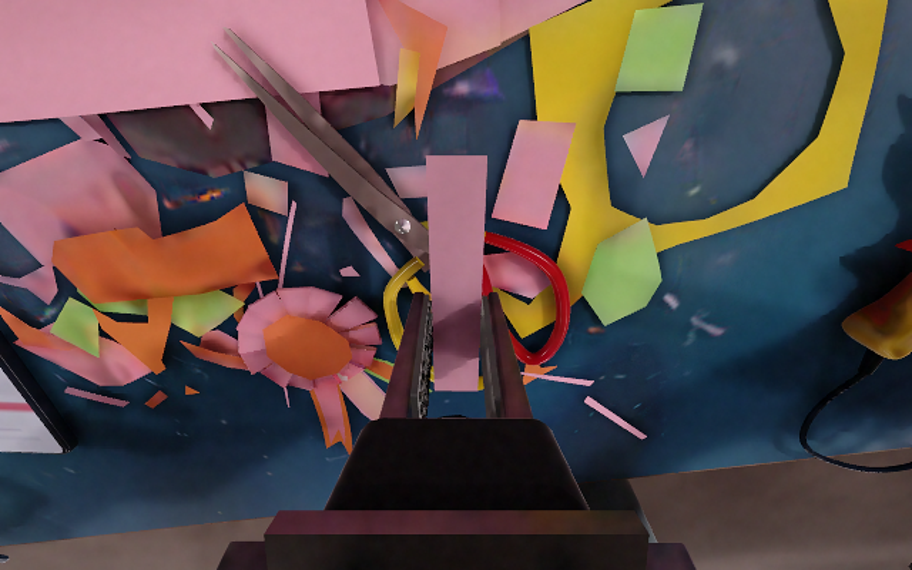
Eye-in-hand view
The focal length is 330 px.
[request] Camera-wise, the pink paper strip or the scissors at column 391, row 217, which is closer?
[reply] the pink paper strip
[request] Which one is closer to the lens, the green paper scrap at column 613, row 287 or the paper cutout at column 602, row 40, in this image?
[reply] the paper cutout
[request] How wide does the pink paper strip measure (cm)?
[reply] roughly 2.0cm
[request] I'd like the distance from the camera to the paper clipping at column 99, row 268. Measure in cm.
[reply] roughly 17.5cm
